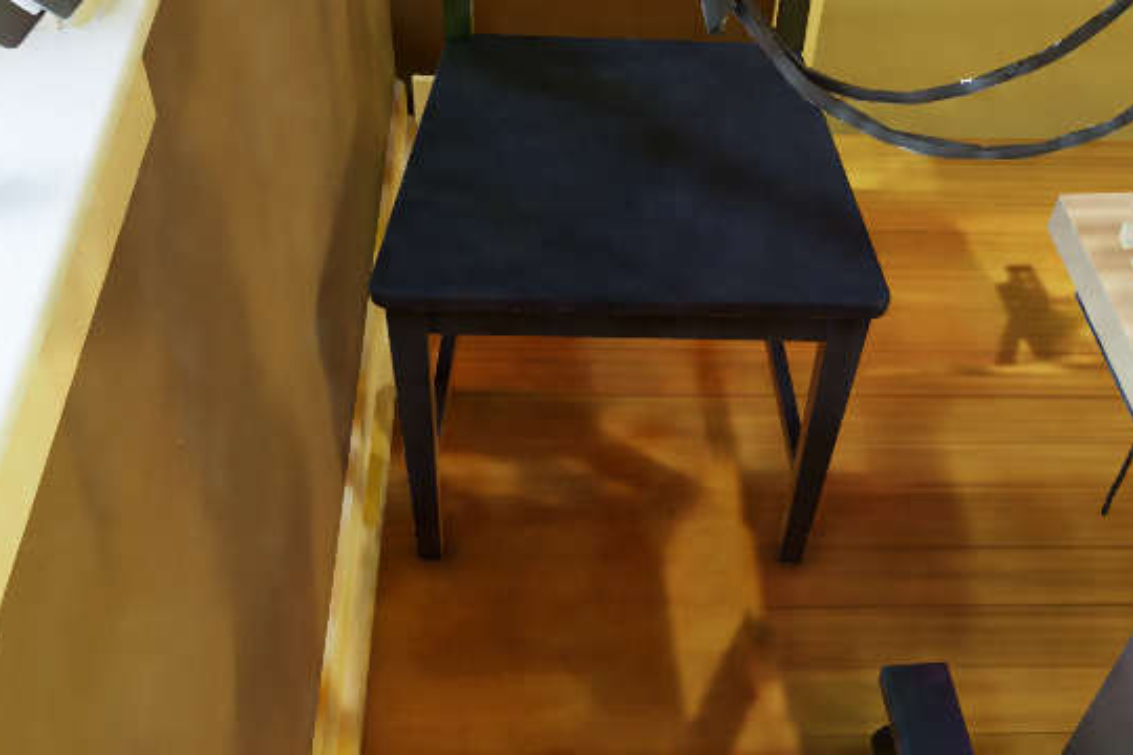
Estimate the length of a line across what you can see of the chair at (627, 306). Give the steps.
Actual span ≈ 48.2 cm
Endpoints: (373, 269), (864, 341)
Apparent span = √((864 − 373)² + (341 − 269)²) = 496 px
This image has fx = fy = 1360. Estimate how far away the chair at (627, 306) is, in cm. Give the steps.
Depth = focal length × actual span / apparent span = 1360 × 48.2 / 496 = 132.2 cm
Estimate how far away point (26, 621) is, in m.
0.594
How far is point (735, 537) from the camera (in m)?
1.665
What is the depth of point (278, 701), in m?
1.171
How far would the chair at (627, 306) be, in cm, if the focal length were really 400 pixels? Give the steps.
Depth = focal length × actual span / apparent span = 400 × 48.2 / 496 = 38.9 cm
